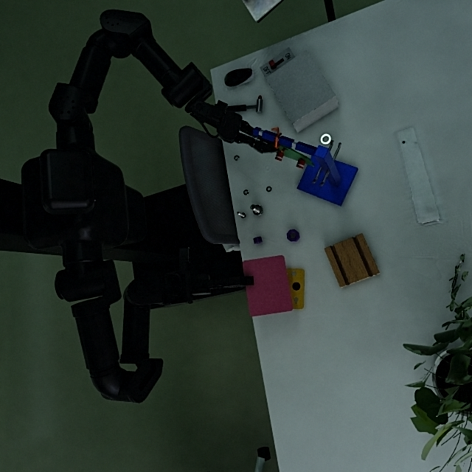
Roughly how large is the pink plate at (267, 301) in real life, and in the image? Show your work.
Actual span ≈ 17.1 cm
Edges: (263, 257), (271, 314)
Span in the image = √((271 − 263)² + (314 − 257)²) = 58 px
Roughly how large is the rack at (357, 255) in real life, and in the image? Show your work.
Actual span ≈ 13.1 cm
Edges: (343, 240), (360, 280)
Span in the image = √((360 − 343)² + (280 − 240)²) = 43 px
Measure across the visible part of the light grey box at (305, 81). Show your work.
Actual span ≈ 15.6 cm
Edges: (278, 99), (321, 72)
Span in the image = √((321 − 278)² + (99 − 72)²) = 51 px
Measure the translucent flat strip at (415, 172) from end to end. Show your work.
Actual span ≈ 29.7 cm
Edges: (403, 129), (429, 221)
Span in the image = √((429 − 403)² + (221 − 129)²) = 96 px
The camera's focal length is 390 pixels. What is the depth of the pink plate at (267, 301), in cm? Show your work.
Distance from the camera = focal length × actual span ÷ span in the image = 390 × 17.1 ÷ 58 = 115.0 cm
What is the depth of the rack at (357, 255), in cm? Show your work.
Distance from the camera = focal length × actual span ÷ span in the image = 390 × 13.1 ÷ 43 = 118.8 cm
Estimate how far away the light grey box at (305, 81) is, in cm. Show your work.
Distance from the camera = focal length × actual span ÷ span in the image = 390 × 15.6 ÷ 51 = 119.3 cm
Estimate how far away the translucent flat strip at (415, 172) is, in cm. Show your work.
Distance from the camera = focal length × actual span ÷ span in the image = 390 × 29.7 ÷ 96 = 120.7 cm
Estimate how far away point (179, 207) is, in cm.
194.1
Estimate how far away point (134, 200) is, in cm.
124.8
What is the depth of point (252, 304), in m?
1.157
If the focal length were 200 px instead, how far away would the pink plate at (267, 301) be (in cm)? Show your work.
Distance from the camera = focal length × actual span ÷ span in the image = 200 × 17.1 ÷ 58 = 59.0 cm
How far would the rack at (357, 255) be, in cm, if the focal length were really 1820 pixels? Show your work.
Distance from the camera = focal length × actual span ÷ span in the image = 1820 × 13.1 ÷ 43 = 554.5 cm
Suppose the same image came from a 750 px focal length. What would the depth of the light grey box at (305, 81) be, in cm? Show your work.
Distance from the camera = focal length × actual span ÷ span in the image = 750 × 15.6 ÷ 51 = 229.4 cm
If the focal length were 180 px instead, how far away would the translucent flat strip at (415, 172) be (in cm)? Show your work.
Distance from the camera = focal length × actual span ÷ span in the image = 180 × 29.7 ÷ 96 = 55.7 cm
